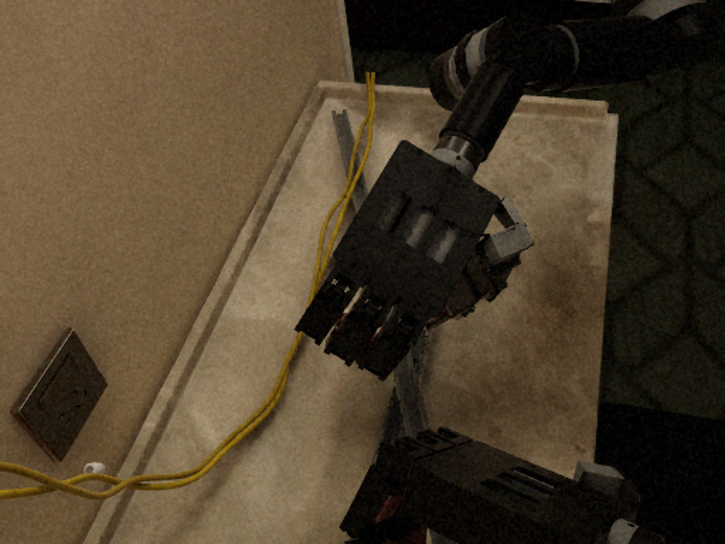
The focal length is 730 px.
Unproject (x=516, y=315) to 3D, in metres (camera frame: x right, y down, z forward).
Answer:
(0.186, 0.052, 0.887)

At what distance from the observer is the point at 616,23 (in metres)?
0.81

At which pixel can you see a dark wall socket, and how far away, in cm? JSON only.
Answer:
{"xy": [70, 377], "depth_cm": 66.4}

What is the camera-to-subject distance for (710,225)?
7.072ft

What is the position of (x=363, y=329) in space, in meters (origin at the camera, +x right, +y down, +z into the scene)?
(0.001, 0.050, 0.637)

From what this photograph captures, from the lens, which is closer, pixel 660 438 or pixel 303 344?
pixel 303 344

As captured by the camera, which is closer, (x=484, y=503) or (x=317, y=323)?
(x=484, y=503)

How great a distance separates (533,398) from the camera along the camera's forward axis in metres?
0.81

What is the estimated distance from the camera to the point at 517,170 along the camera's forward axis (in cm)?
105.6

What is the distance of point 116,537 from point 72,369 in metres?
0.20

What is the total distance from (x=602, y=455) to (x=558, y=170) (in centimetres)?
55.3

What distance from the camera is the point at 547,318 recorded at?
0.88 m

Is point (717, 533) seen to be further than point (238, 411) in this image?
Yes

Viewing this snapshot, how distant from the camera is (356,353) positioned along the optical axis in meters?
0.66

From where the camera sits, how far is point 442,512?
496mm

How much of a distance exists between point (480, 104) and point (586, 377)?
1.111 ft

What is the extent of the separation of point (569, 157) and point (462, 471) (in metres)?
0.67

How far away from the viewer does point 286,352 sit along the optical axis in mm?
884
